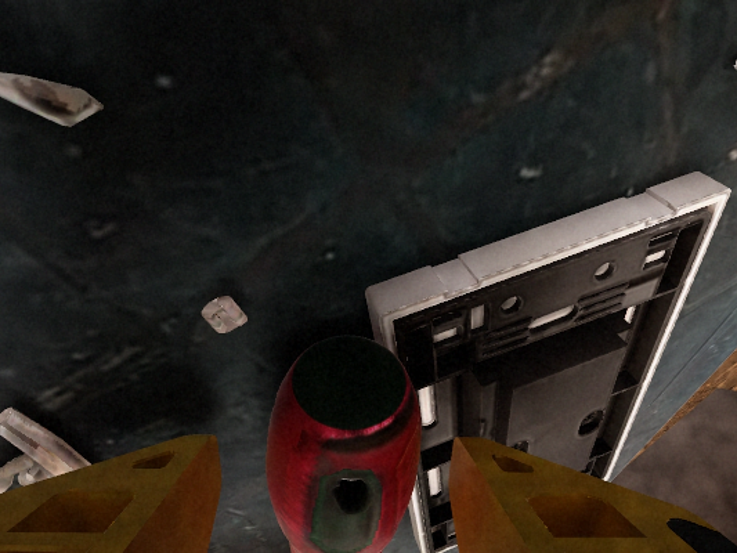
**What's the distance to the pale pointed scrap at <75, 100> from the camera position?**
It's 53 millimetres away.

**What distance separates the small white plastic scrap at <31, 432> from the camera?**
That's 80 millimetres.

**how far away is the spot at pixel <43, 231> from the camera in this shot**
Roughly 64 millimetres.

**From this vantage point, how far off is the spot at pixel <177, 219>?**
Somewhere near 70 millimetres.

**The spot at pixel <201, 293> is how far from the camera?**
It's 79 millimetres away.

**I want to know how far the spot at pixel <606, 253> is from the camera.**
Maybe 94 millimetres.

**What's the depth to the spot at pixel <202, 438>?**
86 millimetres.

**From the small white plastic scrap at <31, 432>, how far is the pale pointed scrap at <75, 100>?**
57 millimetres or so.

